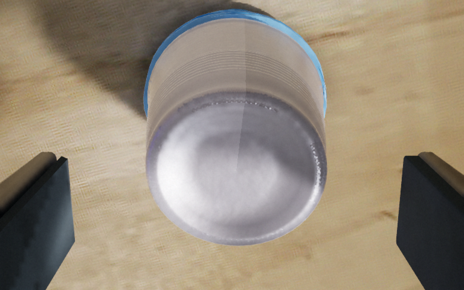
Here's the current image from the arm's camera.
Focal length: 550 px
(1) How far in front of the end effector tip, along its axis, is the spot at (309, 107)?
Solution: 0.027 m.
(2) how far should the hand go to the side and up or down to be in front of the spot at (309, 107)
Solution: Right by 0.020 m and up by 0.015 m.
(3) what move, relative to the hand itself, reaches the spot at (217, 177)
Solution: Left by 0.005 m, up by 0.000 m and forward by 0.014 m.
